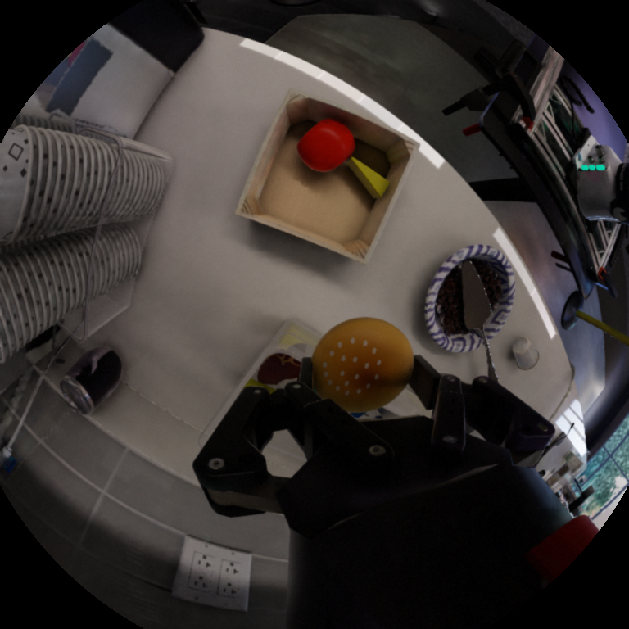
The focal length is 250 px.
In the end effector's frame, what is the left/right and up/down move toward the cake server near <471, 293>?
A: right: 6.6 inches, then up: 1.5 inches B: left: 6.6 inches, then down: 1.5 inches C: left: 6.6 inches, then up: 1.5 inches D: right: 6.6 inches, then down: 1.5 inches
A: right: 6.6 inches, then up: 1.5 inches

In the end effector's frame, what is the left/right and up/down move toward the dark cup near <87, 388>?
A: right: 14.7 inches, then up: 3.6 inches B: left: 14.7 inches, then down: 3.6 inches C: left: 14.7 inches, then up: 3.6 inches D: right: 14.7 inches, then down: 3.6 inches
B: left: 14.7 inches, then down: 3.6 inches

In the end effector's frame, what is the left/right and up/down move toward the toy cheese wedge?
A: right: 1.1 inches, then up: 6.0 inches B: left: 1.1 inches, then up: 6.0 inches C: right: 1.1 inches, then down: 6.0 inches D: left: 1.1 inches, then down: 6.0 inches
A: right: 1.1 inches, then up: 6.0 inches

Would moving the gripper 4.7 inches in its pointing direction leave it still before the dark cup near <87, 388>?
A: Yes B: No
B: No

